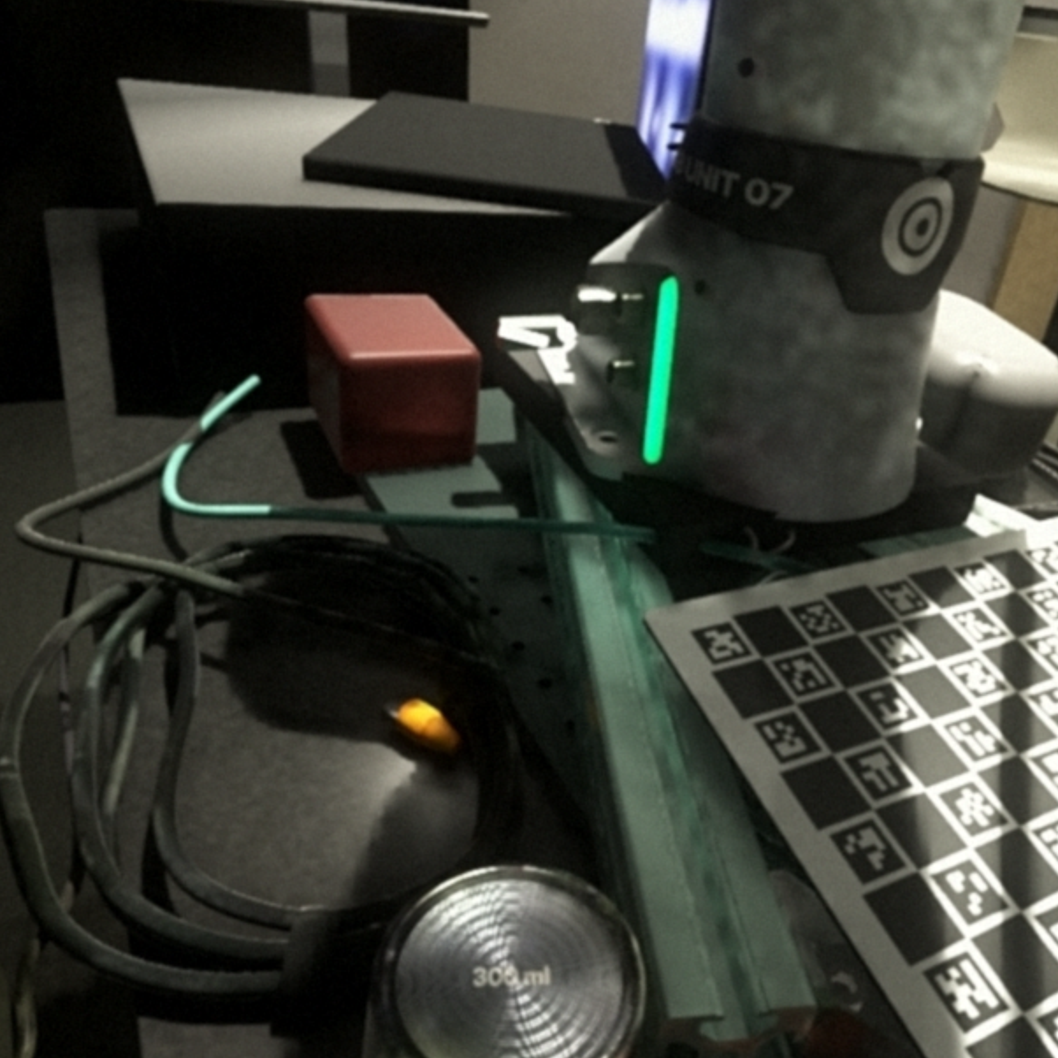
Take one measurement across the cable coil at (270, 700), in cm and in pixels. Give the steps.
Real span ≈ 18.2 cm
Edges: (12, 866), (463, 577)
Span in pixels = √((463 − 12)² + (866 − 577)²) = 536 px
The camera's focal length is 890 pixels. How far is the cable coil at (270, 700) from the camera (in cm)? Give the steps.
Depth = focal length × real span / span in pixels = 890 × 18.2 / 536 = 30.2 cm
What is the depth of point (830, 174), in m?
0.309
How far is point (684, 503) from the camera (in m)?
0.363
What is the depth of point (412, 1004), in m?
0.179
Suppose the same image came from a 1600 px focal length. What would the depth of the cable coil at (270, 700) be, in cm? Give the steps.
Depth = focal length × real span / span in pixels = 1600 × 18.2 / 536 = 54.3 cm
